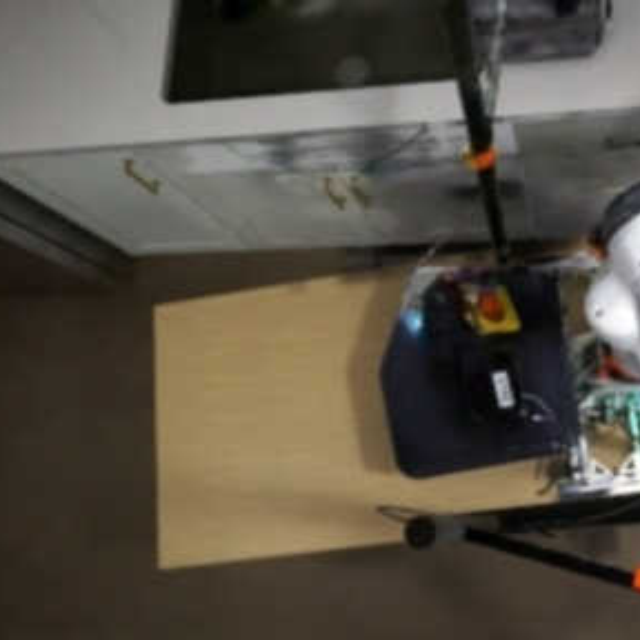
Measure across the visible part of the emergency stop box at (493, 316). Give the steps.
Physical size ≈ 10.3 cm
Edge pixels: (480, 284), (502, 335)
Size in pixels = √((502 − 480)² + (335 − 284)²) = 56 px
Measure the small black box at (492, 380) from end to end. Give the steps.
Physical size ≈ 13.4 cm
Edge pixels: (487, 349), (499, 421)
Size in pixels = √((499 − 487)² + (421 − 349)²) = 73 px
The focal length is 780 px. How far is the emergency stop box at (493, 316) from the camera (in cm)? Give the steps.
Distance = focal length × physical size / size in pixels = 780 × 10.3 / 56 = 143.5 cm
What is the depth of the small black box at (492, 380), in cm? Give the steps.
Distance = focal length × physical size / size in pixels = 780 × 13.4 / 73 = 143.2 cm
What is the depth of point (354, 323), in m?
1.76
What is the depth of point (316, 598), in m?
2.37
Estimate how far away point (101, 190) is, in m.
2.14
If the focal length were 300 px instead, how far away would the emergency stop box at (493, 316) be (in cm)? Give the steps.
Distance = focal length × physical size / size in pixels = 300 × 10.3 / 56 = 55.2 cm
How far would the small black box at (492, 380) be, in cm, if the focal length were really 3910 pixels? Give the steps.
Distance = focal length × physical size / size in pixels = 3910 × 13.4 / 73 = 717.7 cm
